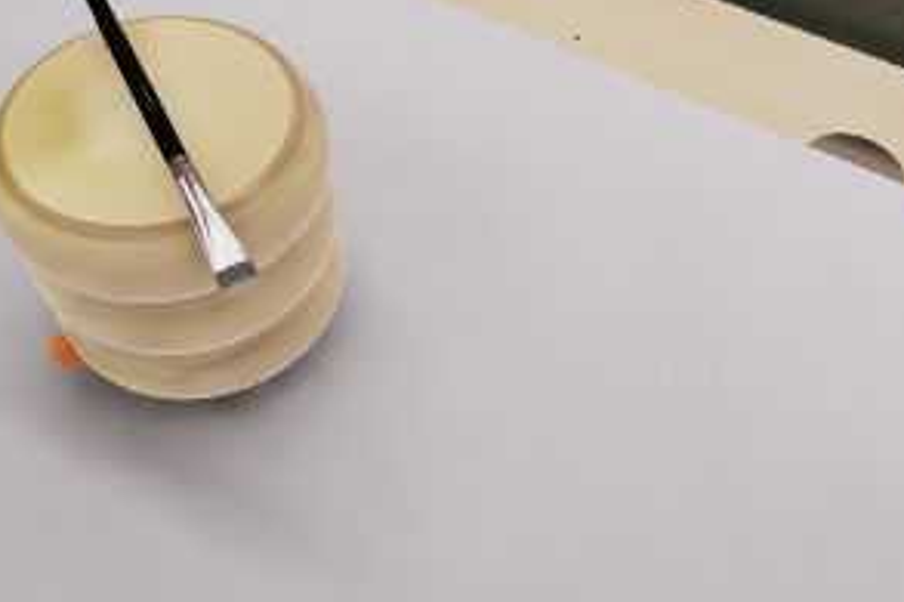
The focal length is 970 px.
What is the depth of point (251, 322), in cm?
31.1
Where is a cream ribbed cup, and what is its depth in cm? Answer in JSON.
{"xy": [53, 162], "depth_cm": 28.1}
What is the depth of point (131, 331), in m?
0.300
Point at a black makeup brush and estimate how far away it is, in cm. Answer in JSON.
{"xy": [211, 223], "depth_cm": 26.6}
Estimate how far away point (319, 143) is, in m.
0.302
